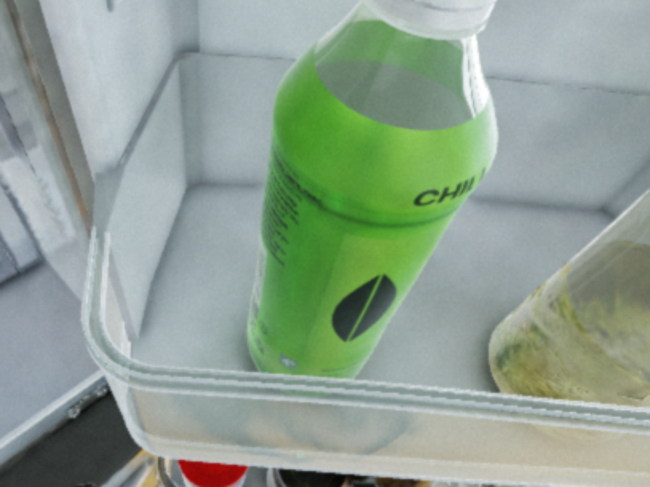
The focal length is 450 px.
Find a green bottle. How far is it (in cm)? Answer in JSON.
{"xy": [382, 192], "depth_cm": 10.9}
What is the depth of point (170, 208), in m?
0.278
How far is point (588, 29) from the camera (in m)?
0.237
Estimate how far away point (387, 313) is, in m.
0.169
